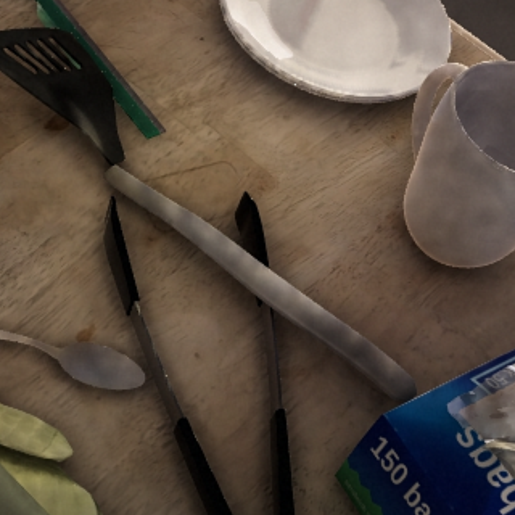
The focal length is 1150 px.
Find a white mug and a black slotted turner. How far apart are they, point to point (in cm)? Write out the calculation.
White mug: at (493, 115), depth ~ 71.4 cm
Black slotted turner: at (92, 115), depth ~ 71.5 cm
Difference in the image plane ~ 25.0 cm
Depth difference = 71.5 - 71.4 = 0.1 cm
Distance = sqrt(difference in the image plane**2 + depth difference**2) = sqrt(25.0**2 + 0.1**2) = 25.0 cm
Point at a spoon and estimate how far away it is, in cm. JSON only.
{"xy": [111, 364], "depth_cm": 63.9}
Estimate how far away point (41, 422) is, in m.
0.591
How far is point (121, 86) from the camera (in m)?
0.758
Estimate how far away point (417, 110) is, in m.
0.747
